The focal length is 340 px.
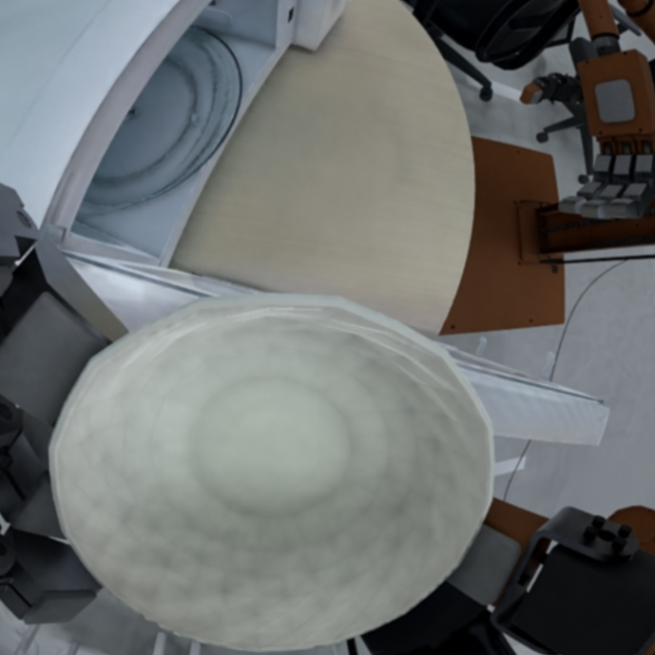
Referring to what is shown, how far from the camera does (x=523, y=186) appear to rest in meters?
0.88

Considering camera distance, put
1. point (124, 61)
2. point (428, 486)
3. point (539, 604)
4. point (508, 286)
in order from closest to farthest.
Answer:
point (539, 604) < point (428, 486) < point (124, 61) < point (508, 286)

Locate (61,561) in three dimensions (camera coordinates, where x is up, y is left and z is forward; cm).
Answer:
(-7.4, 8.3, 6.7)

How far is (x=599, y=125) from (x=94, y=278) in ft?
2.00

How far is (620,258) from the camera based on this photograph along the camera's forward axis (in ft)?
2.07

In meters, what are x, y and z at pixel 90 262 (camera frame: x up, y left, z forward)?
(0.028, 0.108, 0.129)

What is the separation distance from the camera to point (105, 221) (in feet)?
0.99

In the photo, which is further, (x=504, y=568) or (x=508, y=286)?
(x=508, y=286)

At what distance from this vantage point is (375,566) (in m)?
0.09

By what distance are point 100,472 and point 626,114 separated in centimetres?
60.5

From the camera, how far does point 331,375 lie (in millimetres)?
94

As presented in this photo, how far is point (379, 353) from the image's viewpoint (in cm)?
8.1

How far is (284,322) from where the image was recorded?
0.08 metres

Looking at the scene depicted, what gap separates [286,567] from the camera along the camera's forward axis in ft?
0.31

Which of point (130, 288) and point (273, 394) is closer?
point (273, 394)

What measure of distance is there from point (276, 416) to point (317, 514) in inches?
1.51

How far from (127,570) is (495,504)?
105 mm
